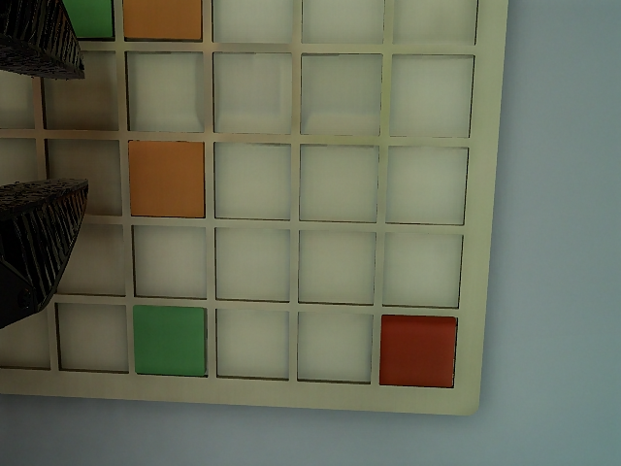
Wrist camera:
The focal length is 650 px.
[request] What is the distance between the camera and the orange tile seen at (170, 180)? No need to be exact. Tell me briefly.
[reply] Around 22 centimeters.
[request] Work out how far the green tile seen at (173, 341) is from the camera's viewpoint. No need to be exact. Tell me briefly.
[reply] That's 23 centimeters.
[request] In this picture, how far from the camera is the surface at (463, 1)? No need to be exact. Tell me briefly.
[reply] 20 centimeters.
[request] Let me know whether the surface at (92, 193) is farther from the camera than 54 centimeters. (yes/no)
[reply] no
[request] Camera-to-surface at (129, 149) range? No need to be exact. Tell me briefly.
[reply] About 22 centimeters from the camera.
